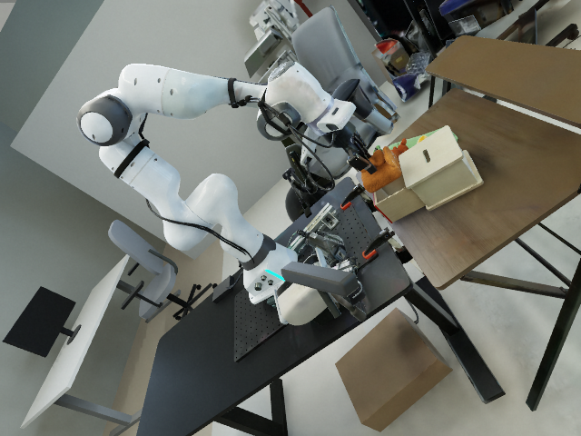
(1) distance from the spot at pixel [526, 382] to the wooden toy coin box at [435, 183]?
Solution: 82.2 centimeters.
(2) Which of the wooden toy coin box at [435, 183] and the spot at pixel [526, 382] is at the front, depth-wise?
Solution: The wooden toy coin box at [435, 183].
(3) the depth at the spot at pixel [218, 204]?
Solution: 94.7 centimeters.
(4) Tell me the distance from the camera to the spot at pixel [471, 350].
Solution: 131.8 centimeters.
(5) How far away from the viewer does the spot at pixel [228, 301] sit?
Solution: 142.6 centimeters.
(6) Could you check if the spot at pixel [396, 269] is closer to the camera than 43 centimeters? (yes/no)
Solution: No.
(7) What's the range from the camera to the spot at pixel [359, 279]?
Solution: 96.5 centimeters.
